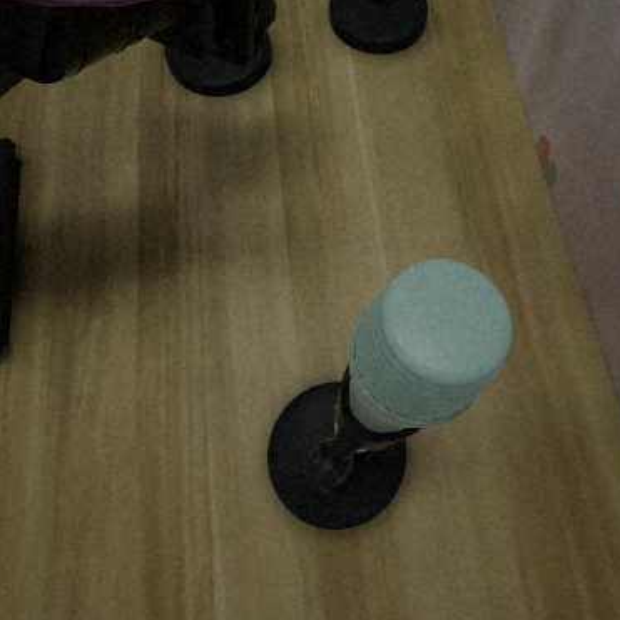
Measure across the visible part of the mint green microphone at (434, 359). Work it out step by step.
True size ≈ 3.8 cm
Edges: (369, 305), (477, 395)
Size in pixels = sqrt((477 - 369)^2 + (395 - 305)^2) = 141 px
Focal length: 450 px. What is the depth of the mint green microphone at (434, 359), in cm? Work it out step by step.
Depth = focal length * true size / size in pixels = 450 * 3.8 / 141 = 12.1 cm
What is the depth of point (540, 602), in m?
0.347
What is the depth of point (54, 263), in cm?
41.4
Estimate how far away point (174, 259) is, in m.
0.420
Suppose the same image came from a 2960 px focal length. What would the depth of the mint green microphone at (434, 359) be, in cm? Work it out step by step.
Depth = focal length * true size / size in pixels = 2960 * 3.8 / 141 = 79.8 cm
